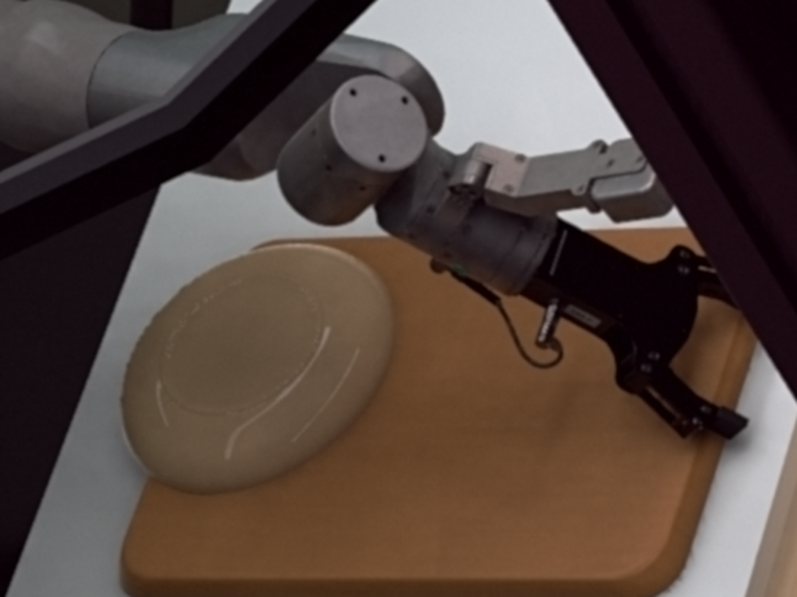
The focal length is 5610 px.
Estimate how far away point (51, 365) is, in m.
3.755
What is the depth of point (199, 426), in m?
3.278
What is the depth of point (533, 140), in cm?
338.2
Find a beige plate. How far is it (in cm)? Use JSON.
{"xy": [208, 384], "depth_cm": 329.6}
